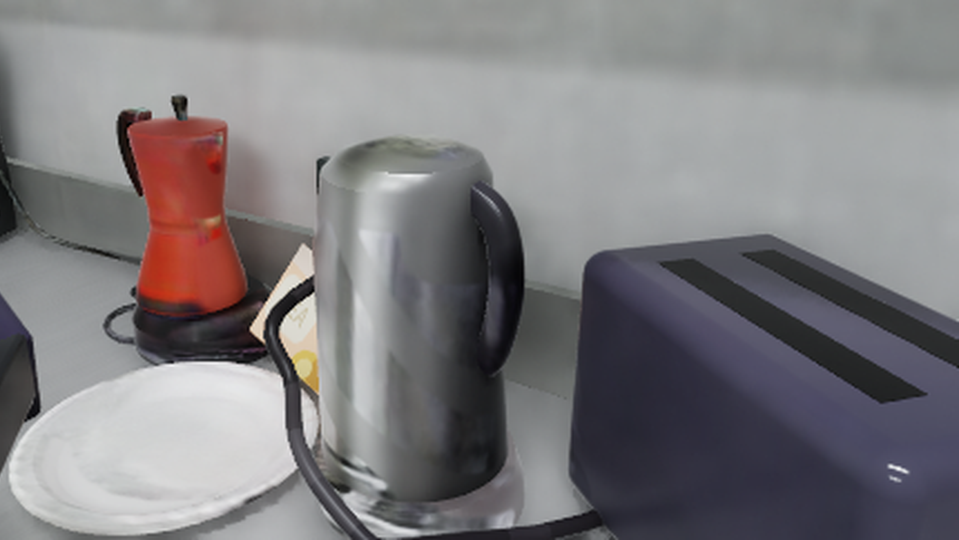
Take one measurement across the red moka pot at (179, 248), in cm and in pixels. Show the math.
Physical span ≈ 19.7 cm
Opposite edges: (171, 116), (194, 314)
Span in the image = √((194 - 171)² + (314 - 116)²) = 199 px
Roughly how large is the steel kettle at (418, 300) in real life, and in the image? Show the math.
Physical span ≈ 25.0 cm
Opposite edges: (418, 133), (418, 502)
Span in the image = 502 - 133 = 369 px
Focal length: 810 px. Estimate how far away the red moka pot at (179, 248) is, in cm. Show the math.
Distance from the camera = focal length × physical span / span in the image = 810 × 19.7 / 199 = 80.2 cm
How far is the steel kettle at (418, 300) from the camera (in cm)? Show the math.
Distance from the camera = focal length × physical span / span in the image = 810 × 25.0 / 369 = 54.9 cm
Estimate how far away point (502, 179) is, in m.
0.74
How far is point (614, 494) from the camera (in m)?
0.54
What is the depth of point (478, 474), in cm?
56.3
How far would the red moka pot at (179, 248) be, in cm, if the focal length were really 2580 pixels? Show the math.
Distance from the camera = focal length × physical span / span in the image = 2580 × 19.7 / 199 = 255.4 cm
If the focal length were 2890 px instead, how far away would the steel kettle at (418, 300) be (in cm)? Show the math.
Distance from the camera = focal length × physical span / span in the image = 2890 × 25.0 / 369 = 195.8 cm
